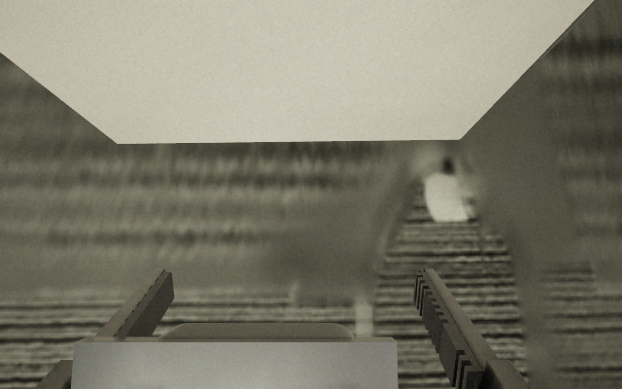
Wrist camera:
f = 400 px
**Tell which is farther away: the spot at pixel (467,358) or the spot at pixel (149,287).**
spot at pixel (149,287)

**Depth to the spot at pixel (345,388), please. Use inches.**
1.3

**Can you estimate how far the spot at pixel (467,358) is from the spot at pixel (233,332) in inches?**
3.2

**depth of the spot at pixel (233,332)
Use inches.**
1.8

